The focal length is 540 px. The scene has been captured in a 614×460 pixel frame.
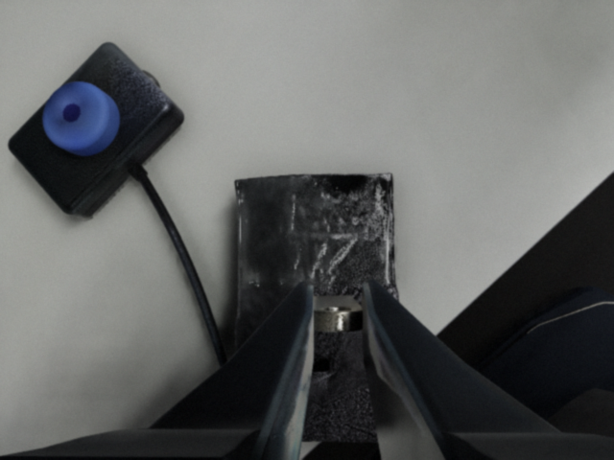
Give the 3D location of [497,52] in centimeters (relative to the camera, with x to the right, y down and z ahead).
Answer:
(8.6, -8.1, 24.5)

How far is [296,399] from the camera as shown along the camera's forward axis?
0.310 ft

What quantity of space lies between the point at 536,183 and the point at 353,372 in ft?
0.376

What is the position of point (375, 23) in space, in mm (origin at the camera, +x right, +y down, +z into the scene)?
(32, -98, 255)

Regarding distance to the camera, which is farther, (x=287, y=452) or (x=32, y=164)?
(x=32, y=164)

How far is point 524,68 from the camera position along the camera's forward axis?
242 mm

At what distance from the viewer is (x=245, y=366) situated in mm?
87

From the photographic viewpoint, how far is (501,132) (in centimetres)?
24.0

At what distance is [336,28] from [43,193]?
0.546 feet

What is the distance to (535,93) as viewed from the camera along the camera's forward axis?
0.787 ft

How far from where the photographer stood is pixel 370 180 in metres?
0.217

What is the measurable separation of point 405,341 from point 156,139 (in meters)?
0.191

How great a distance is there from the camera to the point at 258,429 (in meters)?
0.070

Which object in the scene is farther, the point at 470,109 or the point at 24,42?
the point at 24,42

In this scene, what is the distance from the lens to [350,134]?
250mm

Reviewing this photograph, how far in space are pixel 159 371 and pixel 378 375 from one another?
174 millimetres

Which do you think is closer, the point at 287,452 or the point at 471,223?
the point at 287,452
